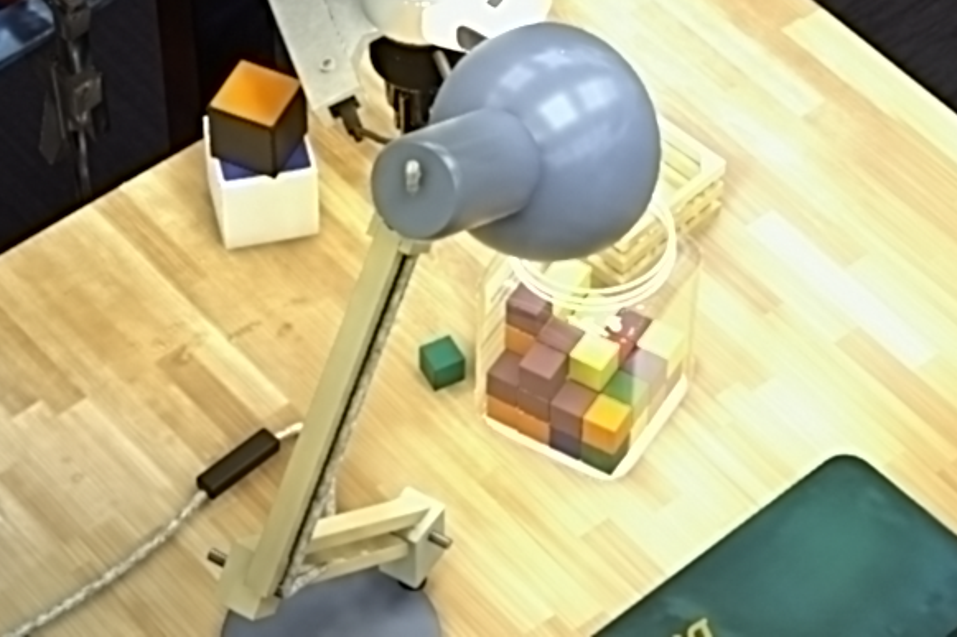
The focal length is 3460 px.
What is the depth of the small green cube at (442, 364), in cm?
245.1
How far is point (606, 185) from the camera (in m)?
2.012
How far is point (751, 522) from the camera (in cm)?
231.2
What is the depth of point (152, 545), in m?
2.367
